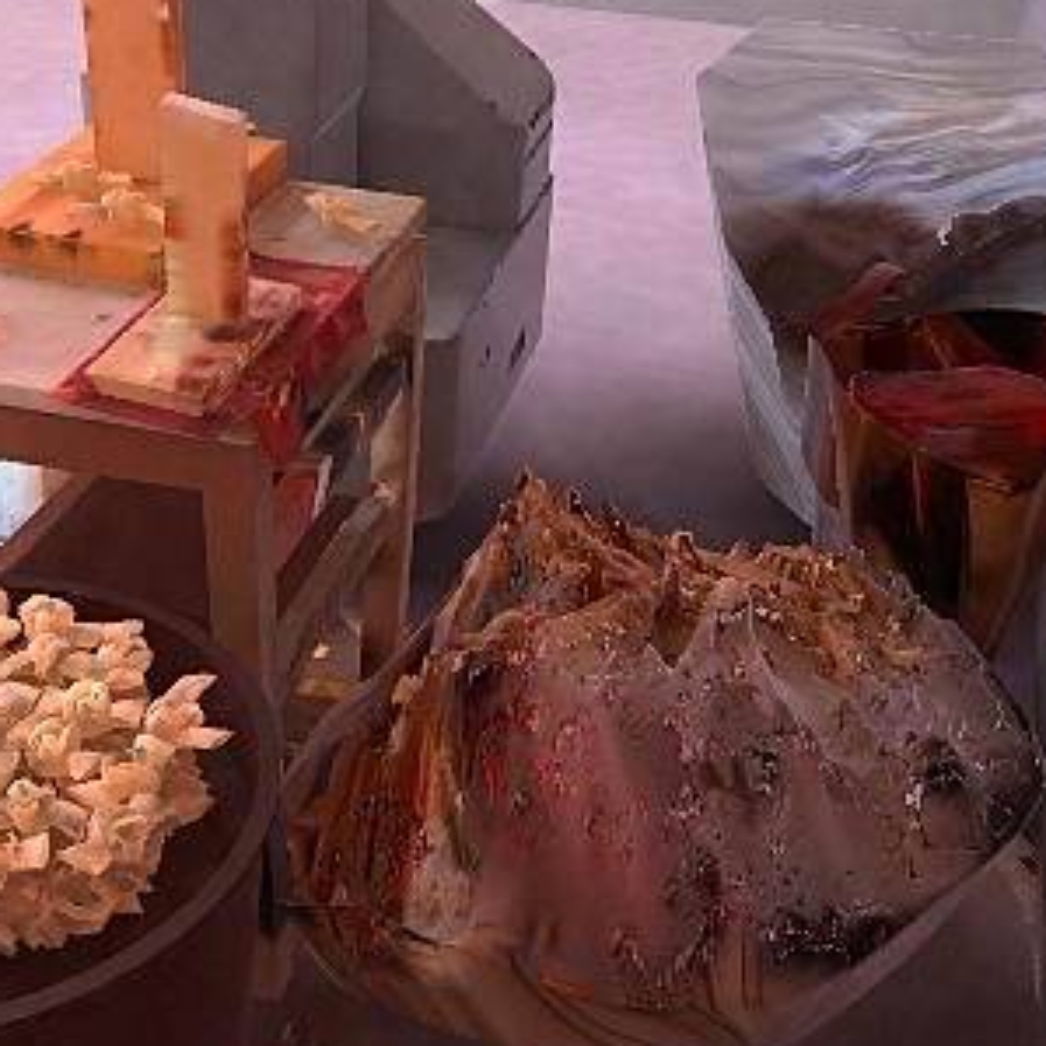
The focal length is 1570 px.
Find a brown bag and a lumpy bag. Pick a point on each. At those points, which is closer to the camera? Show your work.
Brown bag: pixel (1016, 516), depth ≈ 125.5 cm
Lumpy bag: pixel (659, 883), depth ≈ 100.0 cm
Compare the depths: 100.0 < 125.5
Closer: lumpy bag
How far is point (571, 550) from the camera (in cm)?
113.3
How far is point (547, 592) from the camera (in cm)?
110.3
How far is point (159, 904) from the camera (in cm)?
77.4
